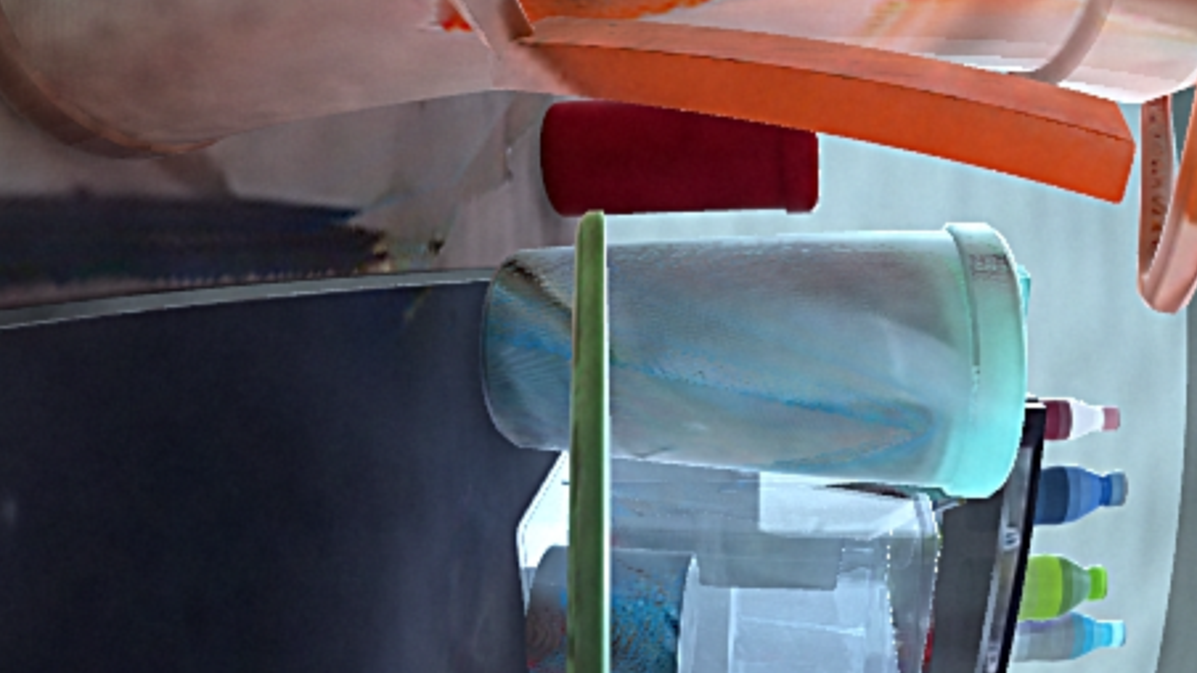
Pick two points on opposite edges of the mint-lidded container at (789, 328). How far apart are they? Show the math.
Real span ~ 10.2 cm
Endpoints: (789, 233), (789, 473)
Span in the image = 473 - 233 = 240 px
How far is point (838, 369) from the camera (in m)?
0.28
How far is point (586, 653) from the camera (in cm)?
10.6
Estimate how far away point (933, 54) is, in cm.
12.8
